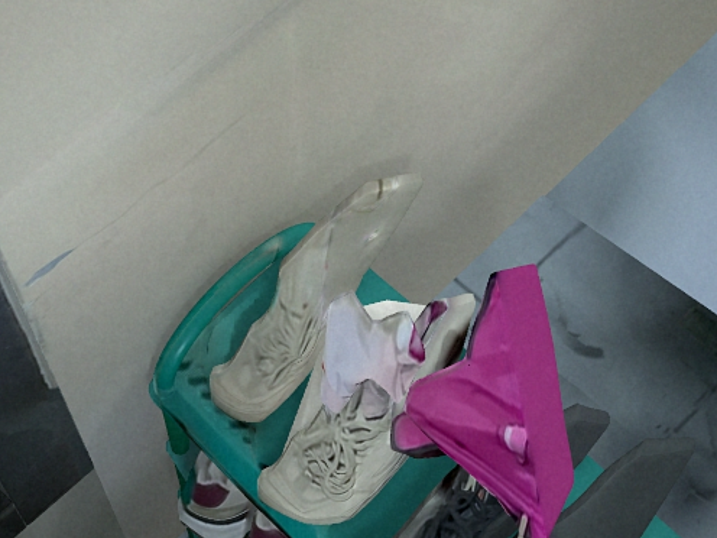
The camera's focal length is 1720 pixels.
Looking through the camera, point [454, 530] is about 1.6 m away.
Point [424, 502] lies at a distance from point [276, 239] of about 0.3 m.
The distance from the camera to the pale pink sock near [396, 334] comes out to 1.7 m.
In this image, the depth of point [424, 502] is roughly 1.7 m.
Point [208, 333] sits 1.8 m from the camera.
Point [380, 204] appears at a camera distance of 1.8 m.
The photo places point [524, 443] at a depth of 1.6 m.
Point [522, 352] appears at a camera distance of 1.7 m.
